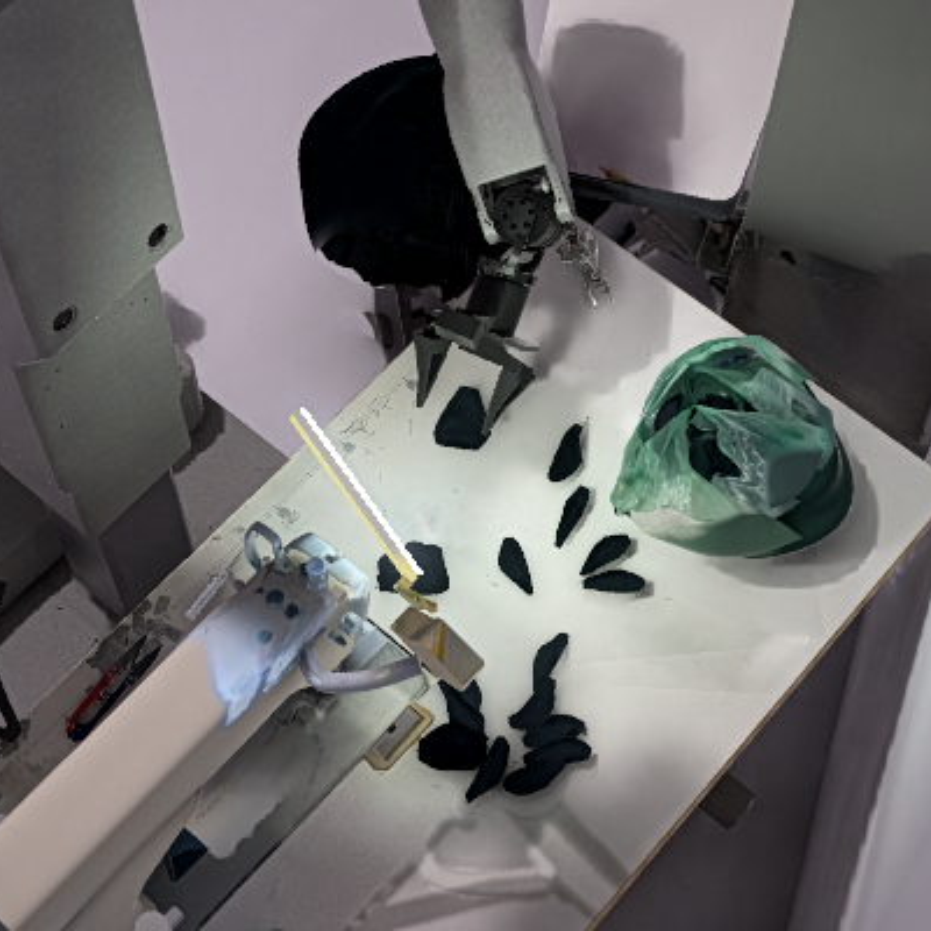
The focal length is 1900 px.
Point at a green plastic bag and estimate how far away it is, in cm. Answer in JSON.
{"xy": [769, 450], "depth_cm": 182.1}
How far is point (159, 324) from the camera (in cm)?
196.6
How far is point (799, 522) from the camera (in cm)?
185.5
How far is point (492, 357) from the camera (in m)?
1.905
